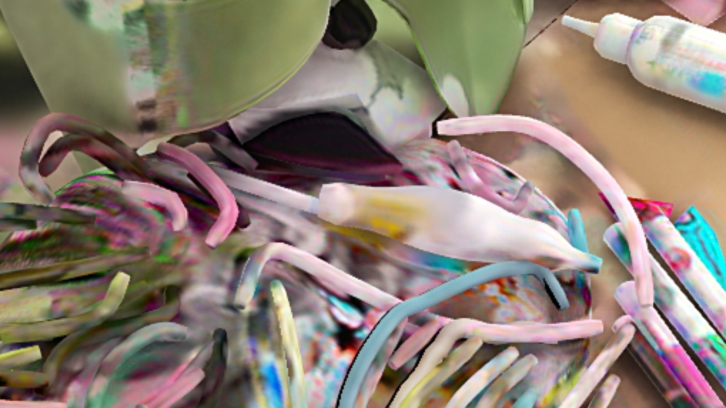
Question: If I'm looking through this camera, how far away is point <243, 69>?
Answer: Roughly 21.8 in.

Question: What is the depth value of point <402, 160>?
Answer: Its depth is about 25.3 in.

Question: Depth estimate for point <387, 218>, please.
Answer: It's roughly 23.5 in from the lens.

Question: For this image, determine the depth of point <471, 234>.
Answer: Its depth is about 23.2 in.

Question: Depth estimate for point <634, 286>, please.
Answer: About 23.2 in.

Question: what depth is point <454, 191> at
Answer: The depth is 23.5 in.

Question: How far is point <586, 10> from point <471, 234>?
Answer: The distance is about 6.1 in.

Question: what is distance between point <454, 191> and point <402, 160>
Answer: The distance is about 2.0 in.

